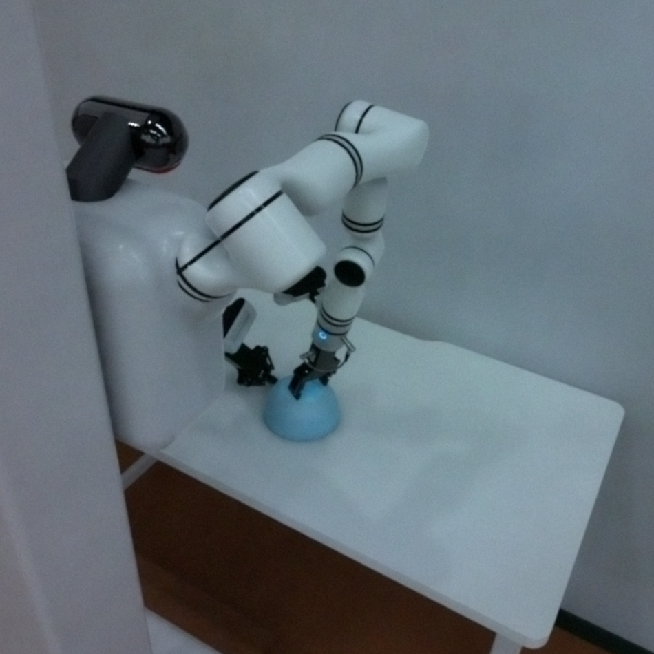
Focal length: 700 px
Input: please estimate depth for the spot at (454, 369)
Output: Approximately 1.49 meters
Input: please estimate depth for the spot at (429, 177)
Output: Approximately 1.39 meters
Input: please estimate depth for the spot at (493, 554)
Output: Approximately 1.10 meters
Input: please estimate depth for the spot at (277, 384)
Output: Approximately 1.32 meters
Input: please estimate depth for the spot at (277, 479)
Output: Approximately 1.21 meters
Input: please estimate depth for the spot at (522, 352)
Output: Approximately 1.48 meters
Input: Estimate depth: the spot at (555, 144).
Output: Approximately 1.24 meters
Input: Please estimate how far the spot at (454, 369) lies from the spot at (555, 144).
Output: Approximately 0.50 meters
